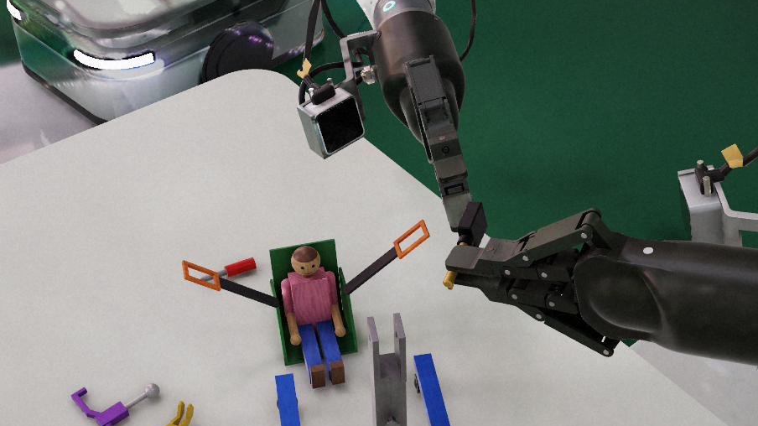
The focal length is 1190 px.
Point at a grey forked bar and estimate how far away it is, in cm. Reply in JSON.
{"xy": [384, 379], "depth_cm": 74.1}
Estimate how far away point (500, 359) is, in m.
1.11
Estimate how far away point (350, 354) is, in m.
1.11
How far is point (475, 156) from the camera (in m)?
2.58
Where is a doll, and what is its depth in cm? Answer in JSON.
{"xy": [303, 309], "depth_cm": 111.2}
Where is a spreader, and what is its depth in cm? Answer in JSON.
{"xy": [116, 413], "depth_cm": 104.8}
